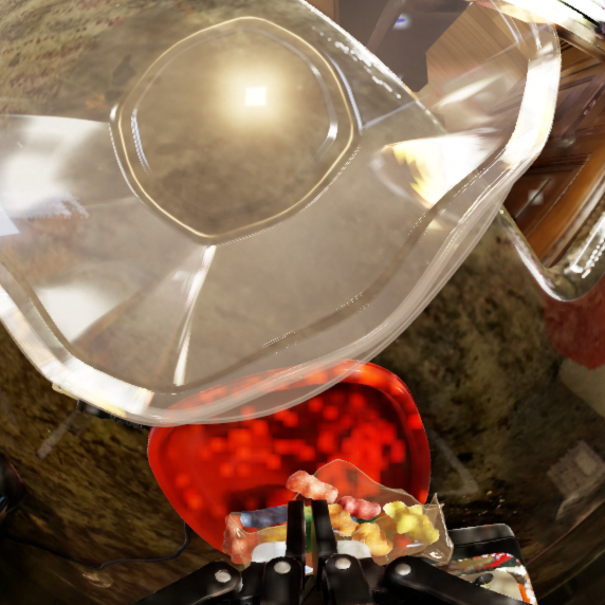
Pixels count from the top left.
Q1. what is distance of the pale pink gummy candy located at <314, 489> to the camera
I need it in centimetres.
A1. Approximately 15.2 centimetres.

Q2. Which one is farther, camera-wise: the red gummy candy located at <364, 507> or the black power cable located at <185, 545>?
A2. The black power cable.

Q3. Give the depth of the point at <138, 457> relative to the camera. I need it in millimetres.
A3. 171 millimetres.

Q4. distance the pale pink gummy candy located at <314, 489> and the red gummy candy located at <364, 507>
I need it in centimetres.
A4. About 3.6 centimetres.

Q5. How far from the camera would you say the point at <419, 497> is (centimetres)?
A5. Somewhere near 16.9 centimetres.

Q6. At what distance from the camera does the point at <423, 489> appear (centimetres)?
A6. Its depth is about 16.6 centimetres.

